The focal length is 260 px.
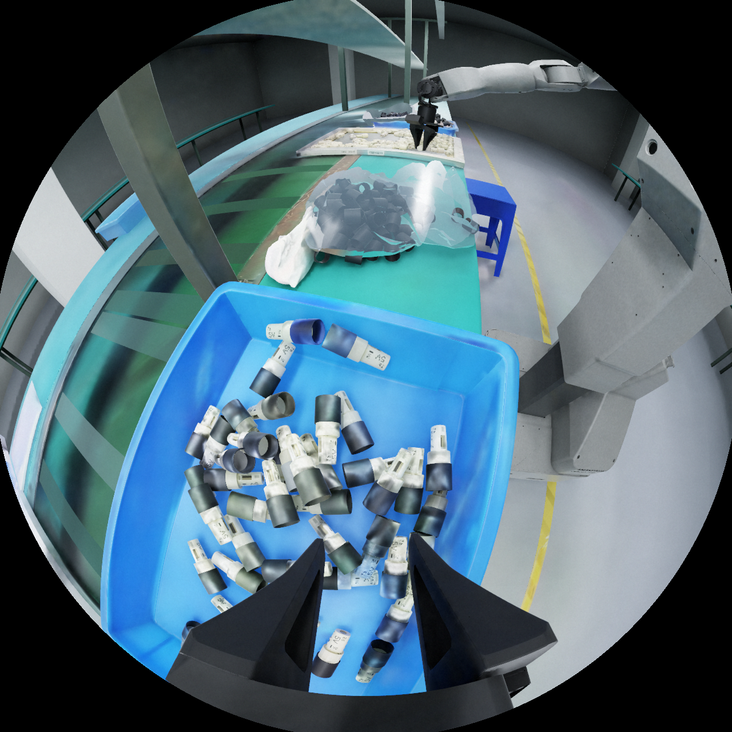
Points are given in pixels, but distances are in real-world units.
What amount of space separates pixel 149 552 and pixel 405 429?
11.90 inches

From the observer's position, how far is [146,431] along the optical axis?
6.29 inches

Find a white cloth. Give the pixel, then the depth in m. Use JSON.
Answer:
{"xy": [283, 265], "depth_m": 0.316}

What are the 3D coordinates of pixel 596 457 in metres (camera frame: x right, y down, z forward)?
(0.684, 0.271, 0.512)

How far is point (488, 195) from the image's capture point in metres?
0.951

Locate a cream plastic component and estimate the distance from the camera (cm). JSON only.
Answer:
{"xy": [341, 637], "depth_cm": 13.1}

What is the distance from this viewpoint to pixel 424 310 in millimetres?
299

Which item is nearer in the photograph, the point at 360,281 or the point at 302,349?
the point at 302,349

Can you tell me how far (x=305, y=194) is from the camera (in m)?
0.461

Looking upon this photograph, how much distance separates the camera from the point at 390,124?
773 mm

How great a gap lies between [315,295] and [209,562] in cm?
27.0

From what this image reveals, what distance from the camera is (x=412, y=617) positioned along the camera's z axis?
0.451 ft

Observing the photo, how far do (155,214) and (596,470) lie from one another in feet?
3.579

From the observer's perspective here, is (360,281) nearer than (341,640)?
No

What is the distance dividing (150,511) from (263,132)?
176.9cm

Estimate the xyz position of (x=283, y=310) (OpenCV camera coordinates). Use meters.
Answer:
(-0.076, -0.051, 0.223)

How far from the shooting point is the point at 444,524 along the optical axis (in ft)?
0.588

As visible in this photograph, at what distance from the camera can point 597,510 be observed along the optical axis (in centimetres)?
70.6

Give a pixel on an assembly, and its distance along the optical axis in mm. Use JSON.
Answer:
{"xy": [378, 647], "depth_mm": 131}

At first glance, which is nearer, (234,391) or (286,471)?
(286,471)
